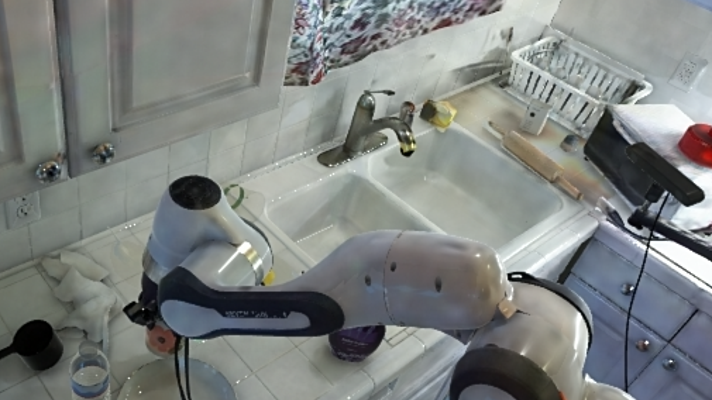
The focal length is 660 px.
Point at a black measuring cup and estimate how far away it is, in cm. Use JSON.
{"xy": [40, 355], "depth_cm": 117.8}
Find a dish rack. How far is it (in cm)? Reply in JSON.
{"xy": [571, 96], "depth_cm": 207.1}
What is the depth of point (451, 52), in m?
2.017
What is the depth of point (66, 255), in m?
1.414
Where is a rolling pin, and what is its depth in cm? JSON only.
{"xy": [556, 172], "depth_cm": 183.1}
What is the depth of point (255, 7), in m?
0.931
